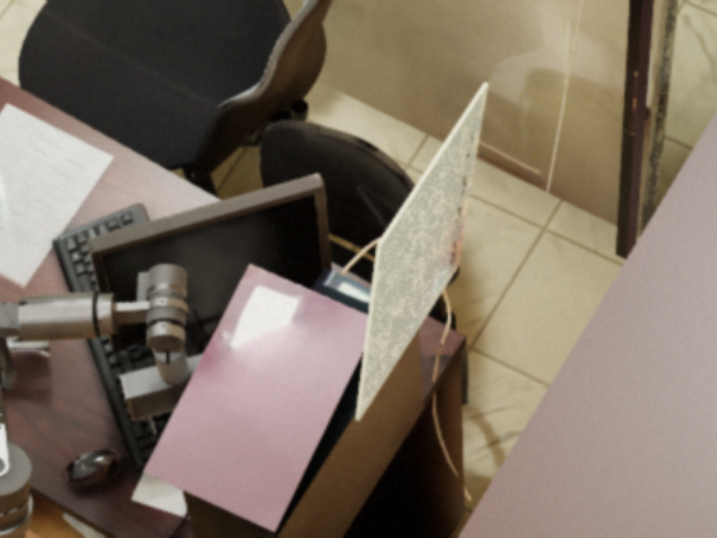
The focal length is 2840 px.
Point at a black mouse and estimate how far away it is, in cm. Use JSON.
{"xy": [103, 461], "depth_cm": 454.8}
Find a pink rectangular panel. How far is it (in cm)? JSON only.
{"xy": [233, 402], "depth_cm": 420.1}
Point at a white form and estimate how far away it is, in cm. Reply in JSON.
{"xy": [15, 175], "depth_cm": 481.8}
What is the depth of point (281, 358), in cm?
422.9
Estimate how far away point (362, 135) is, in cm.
567.2
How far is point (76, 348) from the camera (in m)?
4.669
